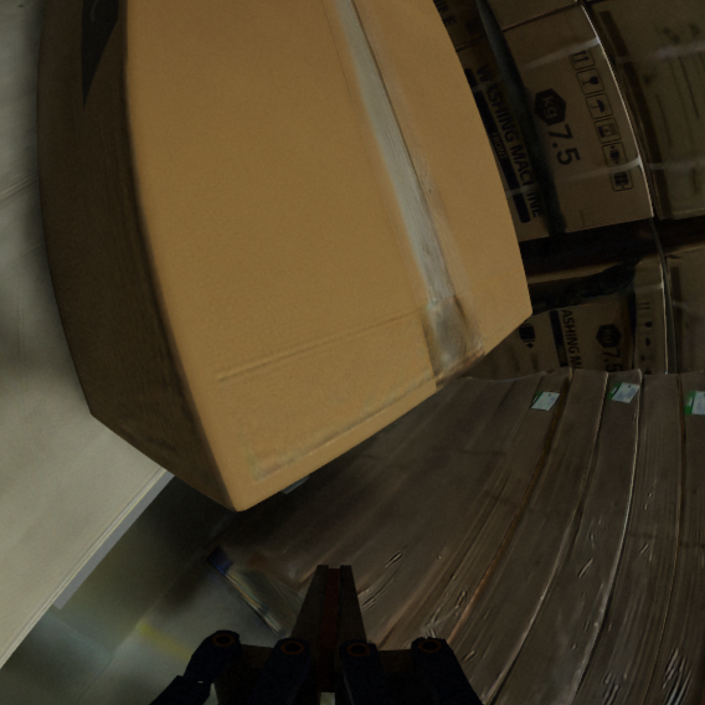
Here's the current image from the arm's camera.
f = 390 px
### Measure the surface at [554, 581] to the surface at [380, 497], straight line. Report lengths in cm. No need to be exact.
About 45 centimeters.

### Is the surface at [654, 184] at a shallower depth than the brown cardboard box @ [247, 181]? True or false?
false

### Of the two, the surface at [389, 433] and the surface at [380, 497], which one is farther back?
The surface at [389, 433] lies farther out.

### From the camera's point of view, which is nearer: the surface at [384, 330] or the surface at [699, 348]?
Going with the surface at [384, 330].

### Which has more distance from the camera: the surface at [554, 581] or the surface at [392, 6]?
Probably the surface at [554, 581].

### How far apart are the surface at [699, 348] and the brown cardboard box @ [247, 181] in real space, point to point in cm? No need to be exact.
Around 140 centimeters.

